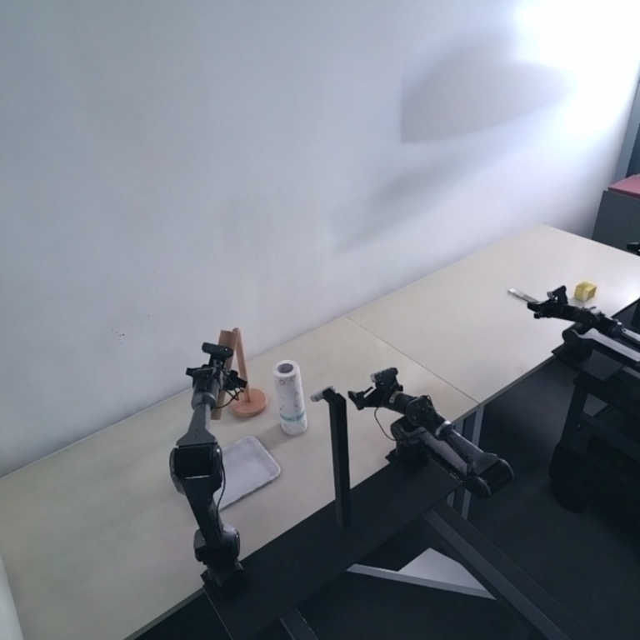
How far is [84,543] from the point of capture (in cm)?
147.8

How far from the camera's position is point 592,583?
2.06 m

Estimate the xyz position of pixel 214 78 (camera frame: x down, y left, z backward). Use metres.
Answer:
(-0.681, 0.298, -1.544)

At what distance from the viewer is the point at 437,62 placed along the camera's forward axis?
200.4 cm

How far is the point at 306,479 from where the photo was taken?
160.8cm

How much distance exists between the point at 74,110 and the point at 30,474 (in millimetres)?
1087

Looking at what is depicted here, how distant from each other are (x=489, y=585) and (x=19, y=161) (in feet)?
5.04

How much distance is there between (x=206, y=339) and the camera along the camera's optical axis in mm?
1920

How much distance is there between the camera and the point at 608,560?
2.13 m

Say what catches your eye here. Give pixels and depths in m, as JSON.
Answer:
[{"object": "white paper towel roll", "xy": [292, 392], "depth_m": 1.654}]

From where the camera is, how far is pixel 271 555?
1384 millimetres

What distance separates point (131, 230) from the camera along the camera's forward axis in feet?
5.22

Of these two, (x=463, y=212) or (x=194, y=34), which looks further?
(x=463, y=212)

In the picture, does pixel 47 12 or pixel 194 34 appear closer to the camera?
pixel 47 12

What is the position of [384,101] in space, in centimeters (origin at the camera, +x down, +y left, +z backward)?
(-77.3, -22.8, -193.4)

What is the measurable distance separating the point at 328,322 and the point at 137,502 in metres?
1.02

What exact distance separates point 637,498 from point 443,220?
133.0 cm
